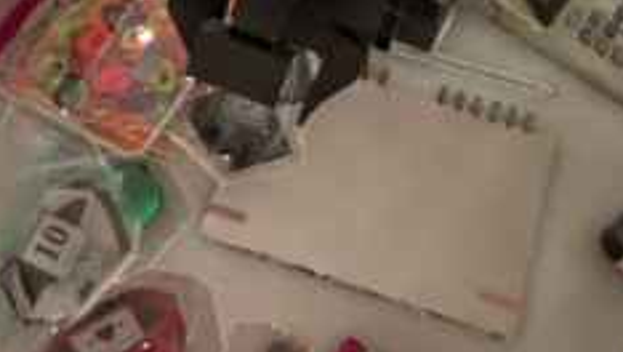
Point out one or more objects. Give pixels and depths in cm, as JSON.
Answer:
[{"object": "bagged grey bow", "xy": [1, 313], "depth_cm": 52.1}, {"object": "spiral notebook", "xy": [429, 212], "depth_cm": 64.3}]

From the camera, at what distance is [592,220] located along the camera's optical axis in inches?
26.43

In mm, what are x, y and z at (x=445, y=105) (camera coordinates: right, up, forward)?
(91, 48, 677)

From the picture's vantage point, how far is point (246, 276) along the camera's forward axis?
619 mm

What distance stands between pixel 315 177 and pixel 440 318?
0.392 ft

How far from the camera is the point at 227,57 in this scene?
1.364 ft

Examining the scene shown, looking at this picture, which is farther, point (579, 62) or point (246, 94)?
point (579, 62)

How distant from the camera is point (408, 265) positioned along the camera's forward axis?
0.626 meters

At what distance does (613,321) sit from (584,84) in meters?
0.174

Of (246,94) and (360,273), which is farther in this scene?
(360,273)

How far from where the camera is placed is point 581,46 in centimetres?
69.8

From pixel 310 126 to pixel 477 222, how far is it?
0.126 metres

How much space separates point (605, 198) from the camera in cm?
67.9

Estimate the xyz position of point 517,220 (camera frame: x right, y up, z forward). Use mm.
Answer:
(134, -29, 650)

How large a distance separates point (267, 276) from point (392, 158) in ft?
0.377

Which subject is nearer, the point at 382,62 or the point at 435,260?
the point at 435,260

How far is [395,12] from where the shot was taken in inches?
26.46

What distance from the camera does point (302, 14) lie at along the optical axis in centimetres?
47.7
